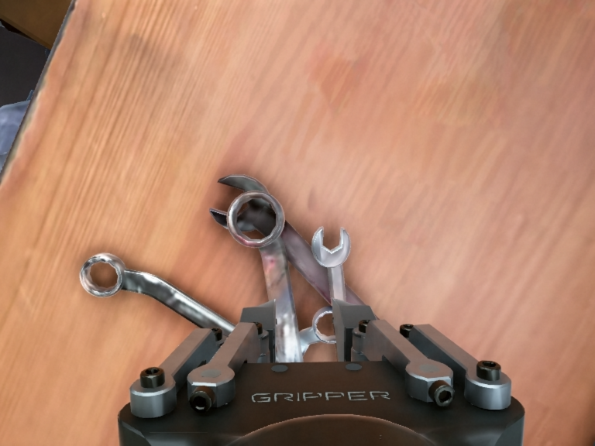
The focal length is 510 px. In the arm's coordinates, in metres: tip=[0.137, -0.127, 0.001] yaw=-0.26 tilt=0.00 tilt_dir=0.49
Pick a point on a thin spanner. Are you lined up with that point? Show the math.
Thin spanner: at (325, 255)
Going straight down, the gripper lands at: (299, 277)
Offset right in the picture ≈ 0.013 m
Offset up in the picture ≈ 0.016 m
Picture right, in the arm's axes = (cos(yaw), sin(yaw)) = (cos(-0.26), sin(-0.26)) = (0.966, -0.257)
Picture up, in the arm's axes = (-sin(yaw), cos(yaw)) = (0.257, 0.966)
Move = offset right × picture right + offset up × picture up = 0.013 × (0.966, -0.257) + 0.016 × (0.257, 0.966) = (0.017, 0.012) m
Target = tip + move = (0.137, -0.127) + (0.017, 0.012) = (0.154, -0.115) m
Distance to move = √(0.017² + 0.012²) = 0.021 m
Lined up (within 0.02 m)? 0.021 ≥ 0.02, so no
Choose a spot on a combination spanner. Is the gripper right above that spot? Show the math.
Combination spanner: at (288, 352)
Going straight down, the gripper lands at: (299, 277)
Offset right in the picture ≈ -0.007 m
Offset up in the picture ≈ -0.037 m
Picture right, in the arm's axes = (cos(yaw), sin(yaw)) = (cos(-0.26), sin(-0.26)) = (0.966, -0.257)
Picture up, in the arm's axes = (-sin(yaw), cos(yaw)) = (0.257, 0.966)
Move = offset right × picture right + offset up × picture up = -0.007 × (0.966, -0.257) + (-0.037) × (0.257, 0.966) = (-0.016, -0.034) m
Target = tip + move = (0.137, -0.127) + (-0.016, -0.034) = (0.121, -0.161) m
Distance to move = √((-0.016)² + (-0.034)²) = 0.038 m
Lined up (within 0.02 m)? 0.038 ≥ 0.02, so no
